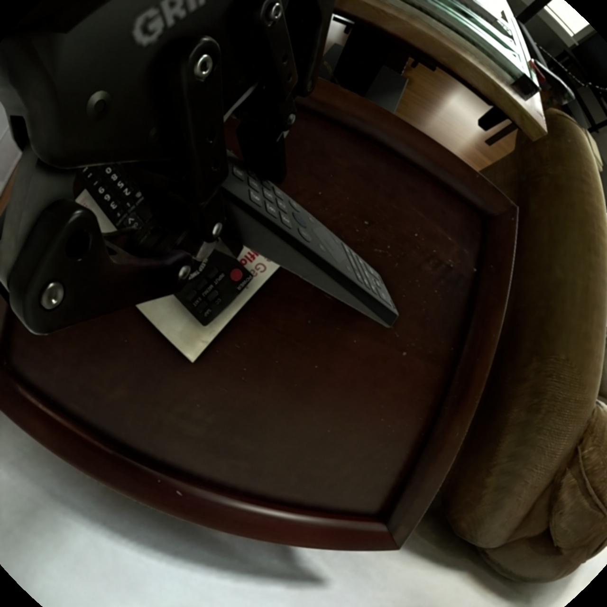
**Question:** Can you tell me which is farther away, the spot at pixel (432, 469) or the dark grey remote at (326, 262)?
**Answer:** The spot at pixel (432, 469)

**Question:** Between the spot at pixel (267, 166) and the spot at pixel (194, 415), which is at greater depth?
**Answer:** The spot at pixel (194, 415)

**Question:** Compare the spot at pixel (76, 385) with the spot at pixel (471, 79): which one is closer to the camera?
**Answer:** The spot at pixel (76, 385)

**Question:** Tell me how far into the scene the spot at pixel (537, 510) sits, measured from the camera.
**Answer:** 237 mm

